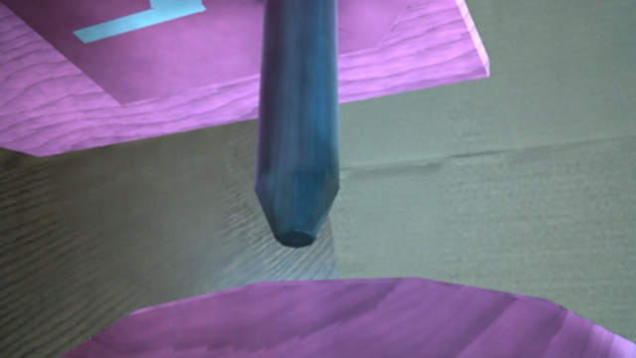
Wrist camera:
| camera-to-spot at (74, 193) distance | 40 centimetres |
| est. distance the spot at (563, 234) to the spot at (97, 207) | 36 centimetres |
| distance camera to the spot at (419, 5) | 16 centimetres |
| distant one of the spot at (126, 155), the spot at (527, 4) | the spot at (527, 4) |
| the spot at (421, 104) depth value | 63 centimetres |
